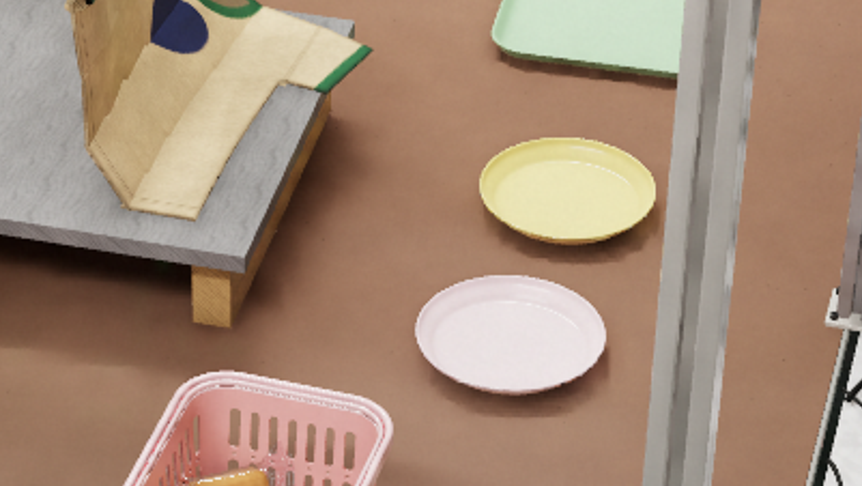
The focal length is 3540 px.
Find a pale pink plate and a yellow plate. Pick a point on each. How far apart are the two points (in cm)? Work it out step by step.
Pale pink plate: pixel (538, 325), depth ≈ 358.8 cm
Yellow plate: pixel (555, 209), depth ≈ 374.6 cm
Gap across the image ≈ 13.2 cm
Depth gap = 374.6 - 358.8 = 15.8 cm
Distance = √(gap across the image² + depth gap²) = √(13.2² + 15.8²) = 20.6 cm
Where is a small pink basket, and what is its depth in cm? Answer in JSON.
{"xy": [216, 450], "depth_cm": 332.2}
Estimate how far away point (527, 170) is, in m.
3.80
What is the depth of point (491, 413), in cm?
348.4
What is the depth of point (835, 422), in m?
4.68
